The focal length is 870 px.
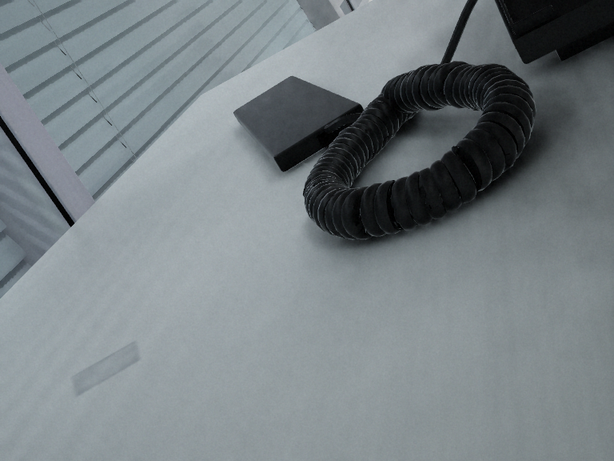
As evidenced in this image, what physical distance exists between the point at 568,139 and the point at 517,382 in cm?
10.9

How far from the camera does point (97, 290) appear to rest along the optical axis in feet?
1.270

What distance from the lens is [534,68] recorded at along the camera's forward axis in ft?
1.071

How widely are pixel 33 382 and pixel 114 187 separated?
313 mm

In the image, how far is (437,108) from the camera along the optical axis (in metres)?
0.319

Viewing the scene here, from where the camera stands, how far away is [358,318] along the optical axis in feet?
0.722

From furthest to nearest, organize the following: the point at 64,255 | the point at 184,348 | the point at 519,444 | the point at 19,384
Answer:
the point at 64,255, the point at 19,384, the point at 184,348, the point at 519,444

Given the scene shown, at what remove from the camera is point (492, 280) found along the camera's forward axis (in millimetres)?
199

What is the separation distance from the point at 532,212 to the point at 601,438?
0.092m

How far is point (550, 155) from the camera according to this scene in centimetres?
24.5

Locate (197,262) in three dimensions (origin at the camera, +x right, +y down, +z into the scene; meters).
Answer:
(-0.043, 0.012, 0.342)

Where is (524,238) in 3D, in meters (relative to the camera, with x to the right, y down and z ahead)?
(0.053, 0.002, 0.209)

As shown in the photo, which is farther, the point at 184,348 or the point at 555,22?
the point at 555,22

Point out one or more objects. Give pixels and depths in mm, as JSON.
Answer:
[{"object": "telephone cord", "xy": [450, 186], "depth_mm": 242}]

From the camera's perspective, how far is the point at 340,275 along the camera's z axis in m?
0.251

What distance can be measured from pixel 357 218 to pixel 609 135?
0.074 metres

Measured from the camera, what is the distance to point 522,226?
216mm

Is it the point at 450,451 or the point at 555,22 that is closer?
the point at 450,451
